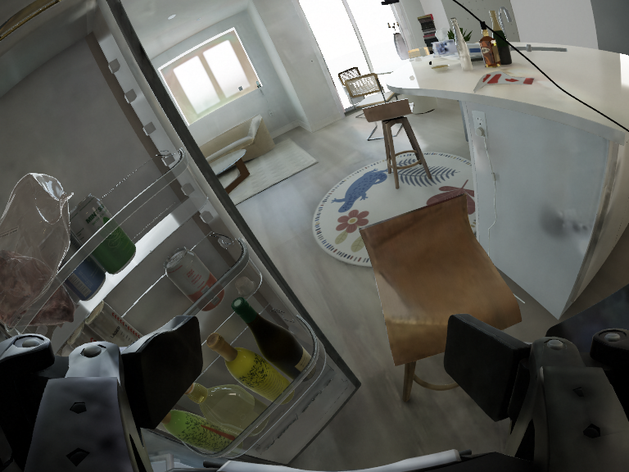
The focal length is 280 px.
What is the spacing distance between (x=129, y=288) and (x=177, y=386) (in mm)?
478

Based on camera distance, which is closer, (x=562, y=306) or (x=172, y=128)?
(x=172, y=128)

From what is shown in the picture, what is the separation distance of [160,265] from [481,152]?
119.7 centimetres

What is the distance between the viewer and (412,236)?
81.5cm

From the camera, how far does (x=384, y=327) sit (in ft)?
4.28

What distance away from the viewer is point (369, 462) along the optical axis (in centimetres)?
81.7

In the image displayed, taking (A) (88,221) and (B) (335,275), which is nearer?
(A) (88,221)

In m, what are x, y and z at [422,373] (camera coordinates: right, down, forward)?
(0.469, 0.598, 1.038)

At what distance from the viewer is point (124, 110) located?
1.174ft

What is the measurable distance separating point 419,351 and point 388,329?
0.10 meters

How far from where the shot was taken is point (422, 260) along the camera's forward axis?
78.8 cm

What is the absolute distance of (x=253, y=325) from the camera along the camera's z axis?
0.46 meters

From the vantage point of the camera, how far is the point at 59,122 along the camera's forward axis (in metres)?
0.28

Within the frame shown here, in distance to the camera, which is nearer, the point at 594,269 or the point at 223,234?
the point at 223,234

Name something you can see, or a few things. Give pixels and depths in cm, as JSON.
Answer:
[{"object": "yellow bottle", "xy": [252, 376], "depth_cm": 45.2}, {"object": "soda can", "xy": [182, 275], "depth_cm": 42.6}, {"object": "brown stool", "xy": [443, 246], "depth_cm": 78.5}, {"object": "dark wine bottle", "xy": [264, 332], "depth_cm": 46.9}]

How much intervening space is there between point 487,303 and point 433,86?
3.241 feet

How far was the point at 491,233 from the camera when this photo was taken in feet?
3.88

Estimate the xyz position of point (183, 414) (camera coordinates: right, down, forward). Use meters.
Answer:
(-0.242, 0.328, 0.394)
